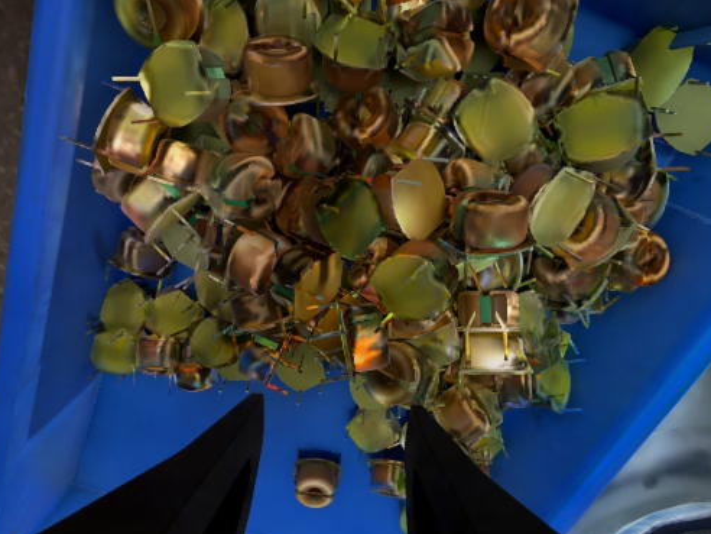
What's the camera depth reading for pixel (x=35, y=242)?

18.2 centimetres or so.

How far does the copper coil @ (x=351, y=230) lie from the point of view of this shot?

The copper coil @ (x=351, y=230) sits about 17.6 centimetres away.

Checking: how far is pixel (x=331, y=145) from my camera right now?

Maybe 19.2 centimetres.

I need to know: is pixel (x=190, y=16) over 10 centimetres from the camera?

yes

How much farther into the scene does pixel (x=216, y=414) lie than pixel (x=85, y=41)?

Pixel (x=216, y=414) sits 14.9 centimetres further back.

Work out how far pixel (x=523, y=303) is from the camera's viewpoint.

Close to 22.6 centimetres.

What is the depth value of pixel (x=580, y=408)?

The depth is 23.4 centimetres.

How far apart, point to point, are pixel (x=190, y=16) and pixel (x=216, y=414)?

Around 23.9 centimetres.

